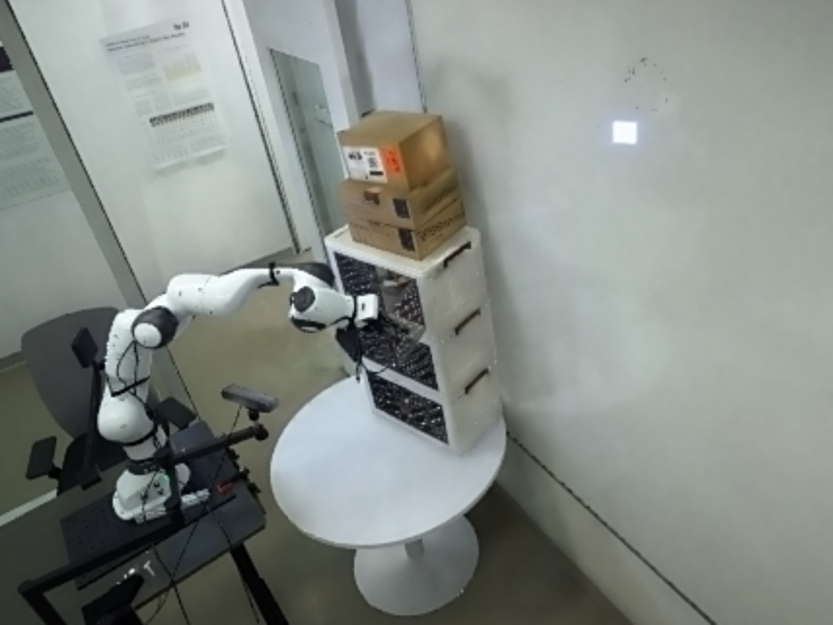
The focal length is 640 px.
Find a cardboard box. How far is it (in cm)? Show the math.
Location: (384, 240)
Edges: (356, 242), (466, 223)
Size in the image = sqrt((466 - 356)**2 + (242 - 223)**2) = 112 px
Physical size ~ 37.8 cm
Distance = focal length * physical size / size in the image = 640 * 37.8 / 112 = 216.0 cm
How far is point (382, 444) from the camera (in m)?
2.47
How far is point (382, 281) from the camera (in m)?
2.35
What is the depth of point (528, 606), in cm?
260.8
